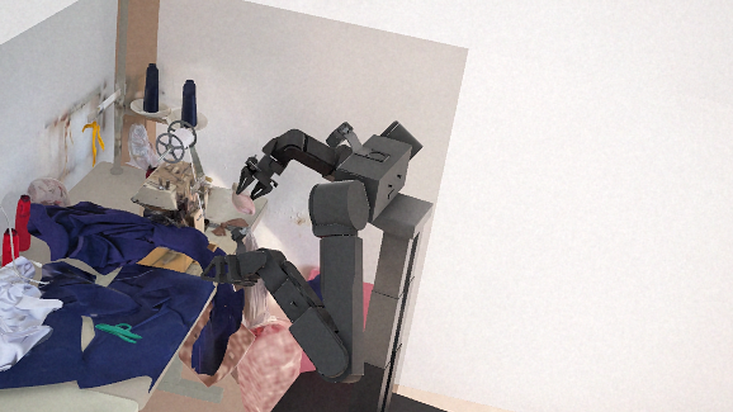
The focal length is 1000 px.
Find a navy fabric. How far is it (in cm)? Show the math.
Position in the image: (67, 278)
Edges: (42, 275), (127, 312)
Apparent span = sqrt((127 - 42)^2 + (312 - 275)^2) = 93 px
Real span ≈ 24.4 cm
Depth = focal length * real span / apparent span = 1000 * 24.4 / 93 = 262.4 cm
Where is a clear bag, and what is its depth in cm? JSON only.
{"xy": [138, 160], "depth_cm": 307.4}
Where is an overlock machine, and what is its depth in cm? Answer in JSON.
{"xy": [168, 194], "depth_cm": 268.8}
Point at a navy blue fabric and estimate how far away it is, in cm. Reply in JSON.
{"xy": [103, 245], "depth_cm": 262.8}
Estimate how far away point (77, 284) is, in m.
2.49
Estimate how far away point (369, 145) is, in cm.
256.9
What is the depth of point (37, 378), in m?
2.23
